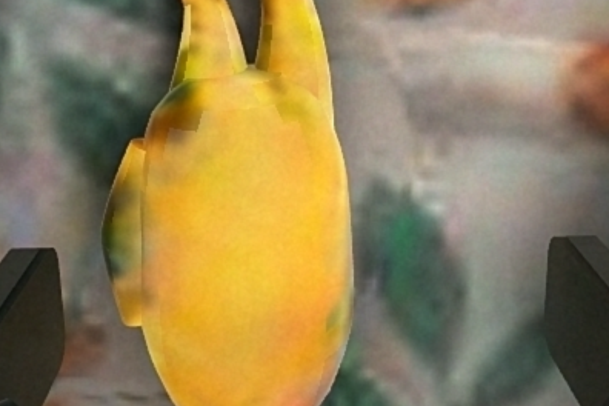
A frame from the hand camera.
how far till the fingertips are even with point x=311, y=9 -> Roughly 0.018 metres.
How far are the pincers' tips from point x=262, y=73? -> Roughly 0.038 metres.
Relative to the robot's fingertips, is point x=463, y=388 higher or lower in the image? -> Lower.
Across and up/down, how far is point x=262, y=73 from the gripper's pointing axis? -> Left: 0.007 metres, then up: 0.035 metres.
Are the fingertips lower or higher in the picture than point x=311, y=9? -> Lower.
